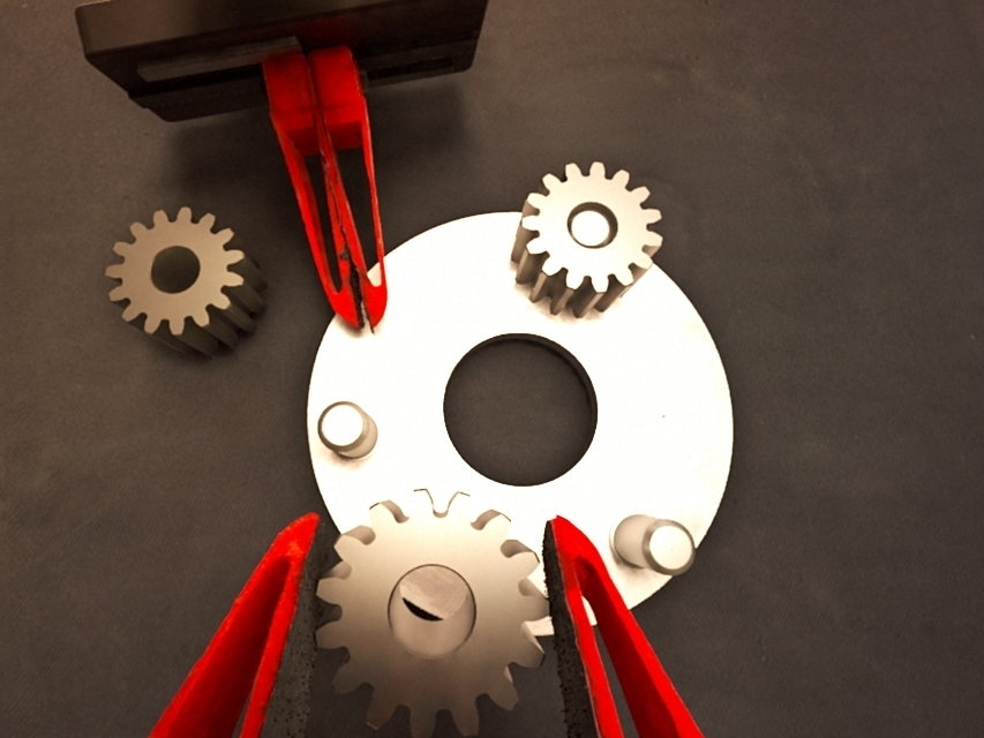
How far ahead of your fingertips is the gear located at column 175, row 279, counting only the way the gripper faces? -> about 9.7 centimetres
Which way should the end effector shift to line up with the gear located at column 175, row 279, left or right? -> left
